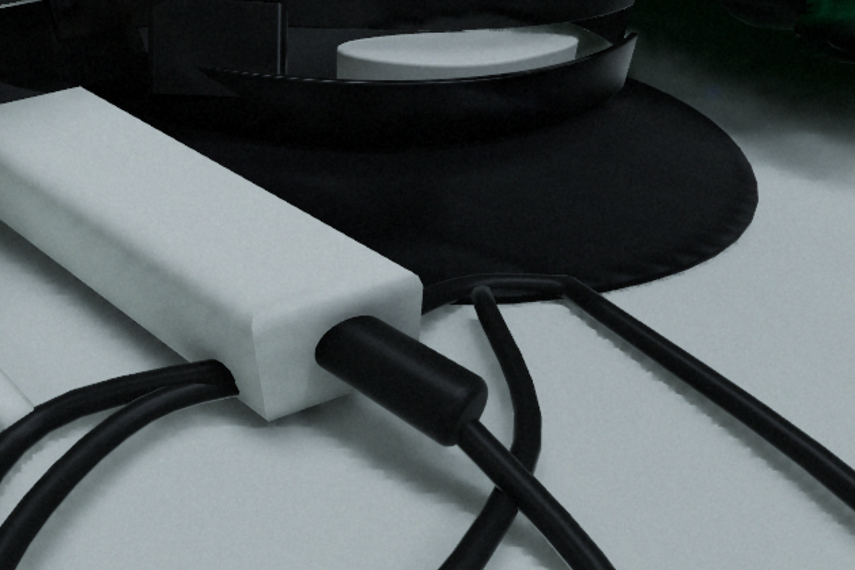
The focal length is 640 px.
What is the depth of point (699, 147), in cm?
21.2
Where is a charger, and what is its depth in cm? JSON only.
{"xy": [29, 157], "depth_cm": 12.7}
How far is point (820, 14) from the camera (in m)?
0.18
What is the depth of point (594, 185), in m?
0.19
